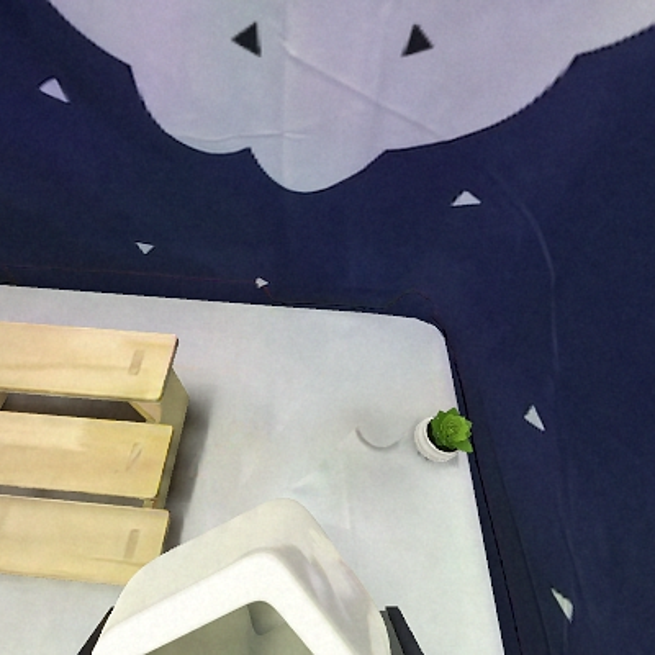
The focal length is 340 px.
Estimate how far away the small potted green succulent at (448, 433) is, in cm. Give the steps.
Real size ≈ 7.0 cm
Edges: (416, 445), (471, 426)
Size in the image = sqrt((471 - 416)^2 + (445 - 426)^2) = 58 px
Distance = focal length * real size / size in the image = 340 * 7.0 / 58 = 41.0 cm
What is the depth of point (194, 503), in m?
0.403
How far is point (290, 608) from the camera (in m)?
0.062
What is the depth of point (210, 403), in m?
0.467
